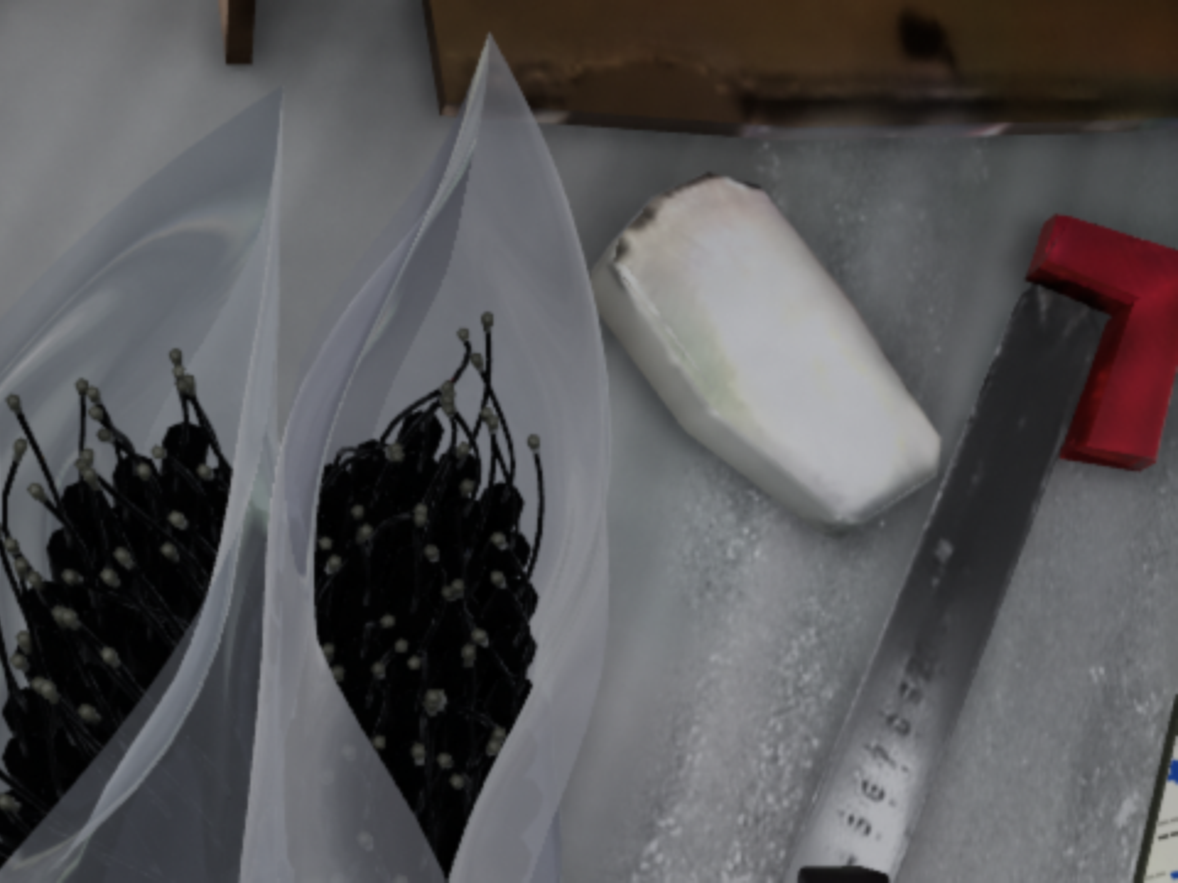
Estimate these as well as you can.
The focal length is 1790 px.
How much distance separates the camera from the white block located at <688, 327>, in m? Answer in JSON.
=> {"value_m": 0.485}
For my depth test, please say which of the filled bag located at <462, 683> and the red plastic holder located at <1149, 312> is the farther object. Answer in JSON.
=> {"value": "red plastic holder"}
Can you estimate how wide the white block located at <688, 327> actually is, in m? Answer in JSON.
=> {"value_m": 0.060}
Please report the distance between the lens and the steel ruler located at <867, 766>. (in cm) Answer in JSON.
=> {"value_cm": 47.5}
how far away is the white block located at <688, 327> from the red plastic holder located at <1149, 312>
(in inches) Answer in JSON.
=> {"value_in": 6.1}
